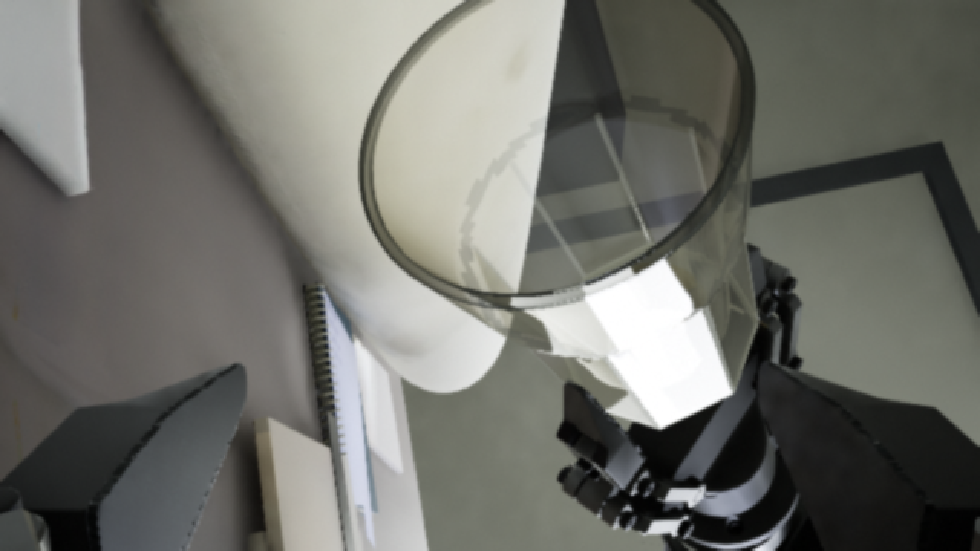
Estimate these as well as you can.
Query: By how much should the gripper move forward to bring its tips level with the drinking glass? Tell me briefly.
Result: The drinking glass: 12.3 cm.
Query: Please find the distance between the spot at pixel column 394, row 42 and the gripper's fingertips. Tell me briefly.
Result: About 42.2 cm from the spot at pixel column 394, row 42.
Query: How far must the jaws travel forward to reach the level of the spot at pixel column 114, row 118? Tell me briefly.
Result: Approx. 36.2 cm.
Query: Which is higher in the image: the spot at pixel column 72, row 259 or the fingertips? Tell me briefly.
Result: The spot at pixel column 72, row 259 is higher in the image.
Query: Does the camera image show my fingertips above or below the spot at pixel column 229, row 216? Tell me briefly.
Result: The fingertips appear below the spot at pixel column 229, row 216 in the camera image.
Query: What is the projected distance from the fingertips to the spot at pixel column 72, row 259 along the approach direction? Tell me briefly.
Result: 25.9 cm.
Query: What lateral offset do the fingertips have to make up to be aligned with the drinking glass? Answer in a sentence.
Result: It's 2.9 cm right.
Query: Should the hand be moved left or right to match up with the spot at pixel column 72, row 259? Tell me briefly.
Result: left
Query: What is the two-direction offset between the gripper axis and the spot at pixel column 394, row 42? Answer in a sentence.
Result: You'd move 5.9 cm left and 4.2 cm up.
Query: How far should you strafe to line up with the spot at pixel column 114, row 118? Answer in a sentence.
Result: It comes to 20.8 cm left.
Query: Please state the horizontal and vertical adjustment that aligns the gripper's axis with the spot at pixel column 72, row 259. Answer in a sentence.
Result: Shift 19.2 cm left and 5.0 cm down.
